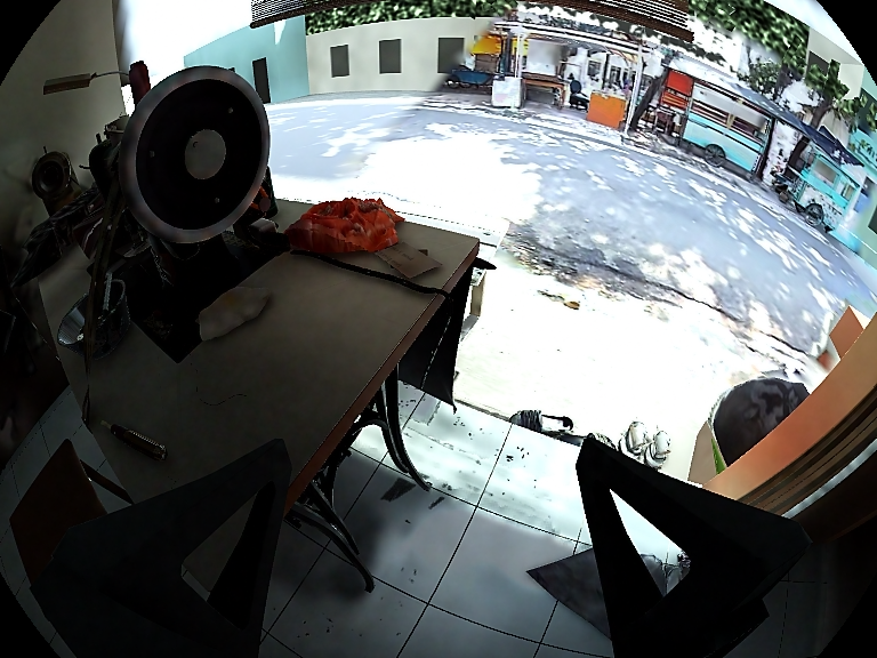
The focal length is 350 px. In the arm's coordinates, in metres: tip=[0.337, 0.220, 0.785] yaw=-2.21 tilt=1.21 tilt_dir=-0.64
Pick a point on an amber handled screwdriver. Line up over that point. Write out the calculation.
Amber handled screwdriver: pixel (134, 440)
Going straight down, the gripper lands at: (430, 589)
Offset right in the picture ≈ -0.208 m
Offset up in the picture ≈ 0.022 m
Picture right, in the arm's axes = (cos(yaw), sin(yaw)) = (cos(-2.21), sin(-2.21)) = (-0.597, -0.803)
Picture up, in the arm's axes = (-sin(yaw), cos(yaw)) = (0.803, -0.597)
Move = offset right × picture right + offset up × picture up = -0.208 × (-0.597, -0.803) + 0.022 × (0.803, -0.597) = (0.142, 0.154) m
Goal = tip + move = (0.337, 0.220) + (0.142, 0.154) = (0.479, 0.374) m
Length of the move = √(0.142² + 0.154²) = 0.209 m
Lined up to begin with (within 0.02 m)? 0.209 ≥ 0.02, so no
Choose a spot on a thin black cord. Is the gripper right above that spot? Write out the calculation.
Thin black cord: pixel (410, 286)
Going straight down, the gripper lands at: (430, 589)
Offset right in the picture ≈ -0.019 m
Offset up in the picture ≈ 0.195 m
Picture right, in the arm's axes = (cos(yaw), sin(yaw)) = (cos(-2.21), sin(-2.21)) = (-0.597, -0.803)
Picture up, in the arm's axes = (-sin(yaw), cos(yaw)) = (0.803, -0.597)
Move = offset right × picture right + offset up × picture up = -0.019 × (-0.597, -0.803) + 0.195 × (0.803, -0.597) = (0.168, -0.101) m
Goal = tip + move = (0.337, 0.220) + (0.168, -0.101) = (0.505, 0.119) m
Length of the move = √(0.168² + (-0.101)²) = 0.196 m
Lined up (within 0.02 m)? 0.196 ≥ 0.02, so no
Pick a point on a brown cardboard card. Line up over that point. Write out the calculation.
Brown cardboard card: pixel (404, 258)
Going straight down, the gripper lands at: (430, 589)
Offset right in the picture ≈ -0.027 m
Offset up in the picture ≈ 0.244 m
Picture right, in the arm's axes = (cos(yaw), sin(yaw)) = (cos(-2.21), sin(-2.21)) = (-0.597, -0.803)
Picture up, in the arm's axes = (-sin(yaw), cos(yaw)) = (0.803, -0.597)
Move = offset right × picture right + offset up × picture up = -0.027 × (-0.597, -0.803) + 0.244 × (0.803, -0.597) = (0.212, -0.124) m
Goal = tip + move = (0.337, 0.220) + (0.212, -0.124) = (0.549, 0.096) m
Length of the move = √(0.212² + (-0.124)²) = 0.246 m
Lined up to begin with (within 0.02 m)? 0.246 ≥ 0.02, so no
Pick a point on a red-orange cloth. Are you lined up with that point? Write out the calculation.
Red-orange cloth: pixel (342, 224)
Going straight down, the gripper lands at: (430, 589)
Offset right in the picture ≈ -0.094 m
Offset up in the picture ≈ 0.272 m
Picture right, in the arm's axes = (cos(yaw), sin(yaw)) = (cos(-2.21), sin(-2.21)) = (-0.597, -0.803)
Picture up, in the arm's axes = (-sin(yaw), cos(yaw)) = (0.803, -0.597)
Move = offset right × picture right + offset up × picture up = -0.094 × (-0.597, -0.803) + 0.272 × (0.803, -0.597) = (0.275, -0.087) m
Goal = tip + move = (0.337, 0.220) + (0.275, -0.087) = (0.612, 0.133) m
Length of the move = √(0.275² + (-0.087)²) = 0.288 m
Lined up (within 0.02 m)? 0.288 ≥ 0.02, so no
